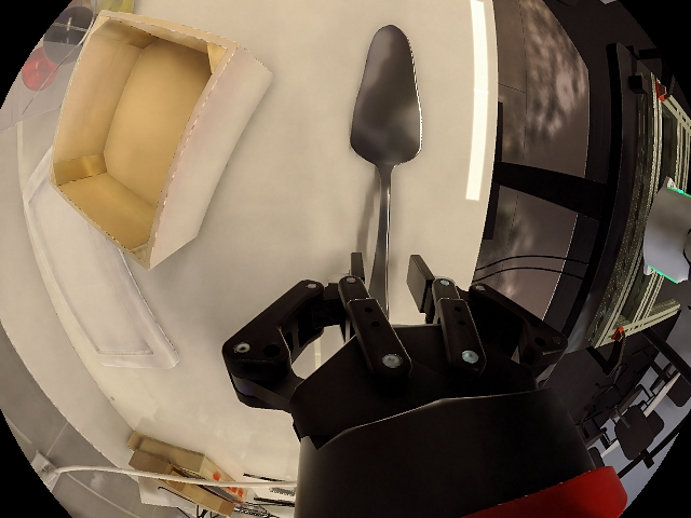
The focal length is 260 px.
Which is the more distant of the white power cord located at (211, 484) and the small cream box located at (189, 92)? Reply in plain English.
The white power cord, by depth.
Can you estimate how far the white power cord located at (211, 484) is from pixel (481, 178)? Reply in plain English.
48.5 centimetres or so.
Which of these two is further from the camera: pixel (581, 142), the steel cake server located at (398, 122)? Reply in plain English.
Pixel (581, 142) is farther.
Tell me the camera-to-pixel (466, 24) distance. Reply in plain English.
Roughly 11.4 centimetres from the viewpoint.
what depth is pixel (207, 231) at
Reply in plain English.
Close to 17.9 centimetres.
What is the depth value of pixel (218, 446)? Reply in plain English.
Its depth is about 33.1 centimetres.
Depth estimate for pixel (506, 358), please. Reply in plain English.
7.6 centimetres.
